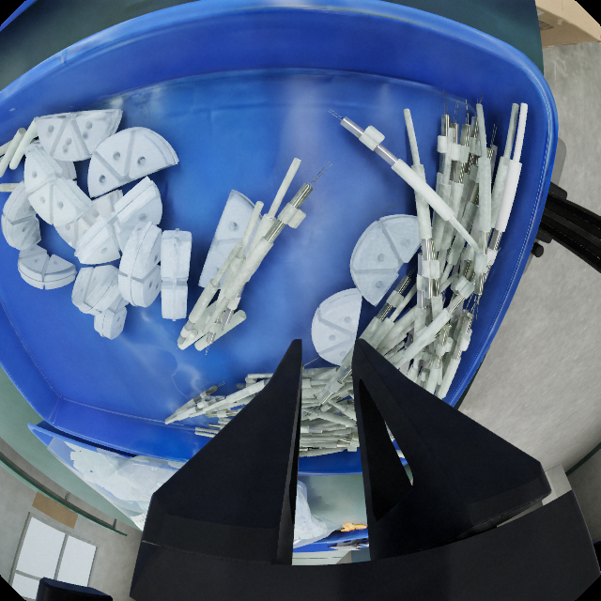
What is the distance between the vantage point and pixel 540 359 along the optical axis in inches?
46.69

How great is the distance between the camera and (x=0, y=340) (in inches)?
4.96

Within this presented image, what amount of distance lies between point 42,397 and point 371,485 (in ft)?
0.903

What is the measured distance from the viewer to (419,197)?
8.6cm

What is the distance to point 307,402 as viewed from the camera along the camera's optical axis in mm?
140

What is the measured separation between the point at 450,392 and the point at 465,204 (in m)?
0.092

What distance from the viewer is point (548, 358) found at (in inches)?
46.77

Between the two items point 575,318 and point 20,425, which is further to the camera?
point 575,318

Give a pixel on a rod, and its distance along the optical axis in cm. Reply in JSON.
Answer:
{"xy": [429, 268], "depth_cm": 9.3}

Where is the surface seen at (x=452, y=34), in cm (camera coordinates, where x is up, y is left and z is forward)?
(7.2, -4.1, 4.3)

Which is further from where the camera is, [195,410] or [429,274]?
[195,410]

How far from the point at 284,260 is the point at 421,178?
6.2 centimetres

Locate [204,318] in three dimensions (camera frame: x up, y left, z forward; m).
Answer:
(-0.008, 0.044, 0.124)

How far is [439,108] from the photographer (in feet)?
0.253

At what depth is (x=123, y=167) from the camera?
8.0cm

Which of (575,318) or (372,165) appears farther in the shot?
(575,318)

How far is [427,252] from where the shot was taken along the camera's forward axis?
0.092 m

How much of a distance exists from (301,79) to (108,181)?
0.260ft
